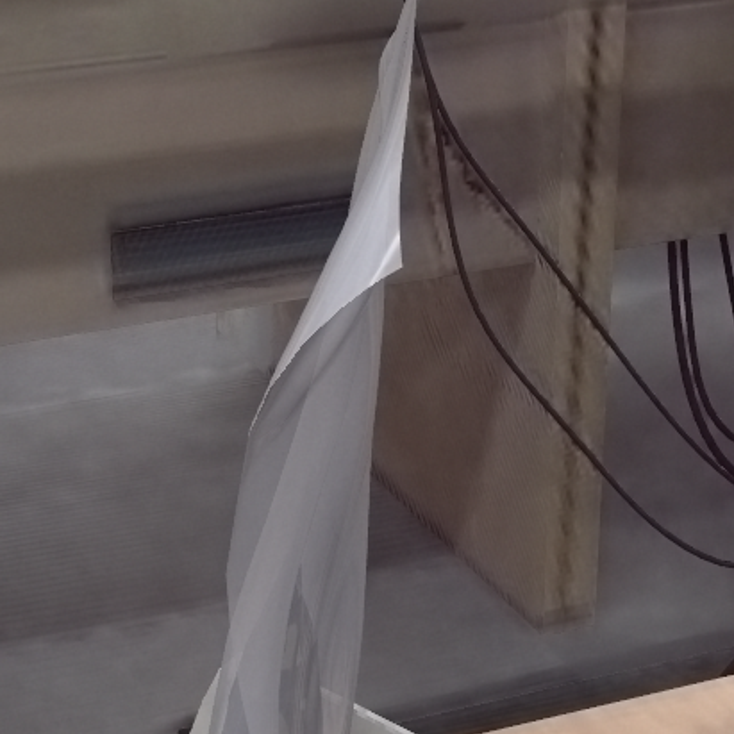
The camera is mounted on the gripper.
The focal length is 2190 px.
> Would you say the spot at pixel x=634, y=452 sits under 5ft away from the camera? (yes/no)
No
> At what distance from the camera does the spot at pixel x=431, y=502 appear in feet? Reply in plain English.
I'd say 6.6ft.
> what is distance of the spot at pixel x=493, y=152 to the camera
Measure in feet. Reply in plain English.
About 5.5ft from the camera.
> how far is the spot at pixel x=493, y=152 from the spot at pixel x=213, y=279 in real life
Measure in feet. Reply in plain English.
Around 0.8ft.
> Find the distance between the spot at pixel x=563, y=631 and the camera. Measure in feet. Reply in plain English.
It's 6.0ft away.
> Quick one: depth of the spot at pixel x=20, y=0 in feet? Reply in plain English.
Around 4.9ft.
